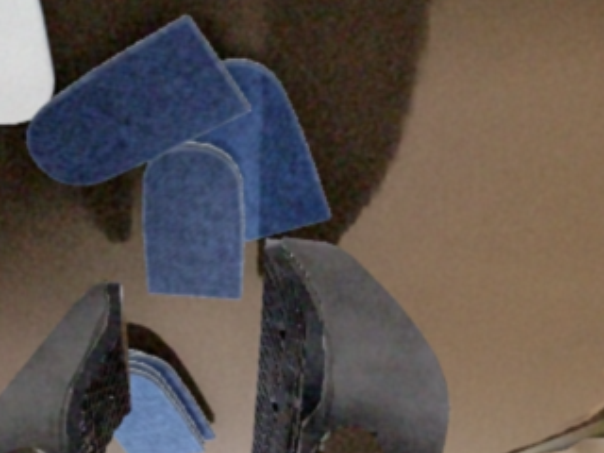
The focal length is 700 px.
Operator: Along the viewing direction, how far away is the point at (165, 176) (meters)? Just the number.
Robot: 0.120
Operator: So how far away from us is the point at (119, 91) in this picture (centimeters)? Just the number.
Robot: 10.7
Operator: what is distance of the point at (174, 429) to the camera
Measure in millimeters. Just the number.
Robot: 160
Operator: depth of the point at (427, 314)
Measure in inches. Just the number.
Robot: 6.1
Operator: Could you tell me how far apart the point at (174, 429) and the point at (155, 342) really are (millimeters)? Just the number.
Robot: 24
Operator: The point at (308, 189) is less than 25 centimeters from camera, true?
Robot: yes
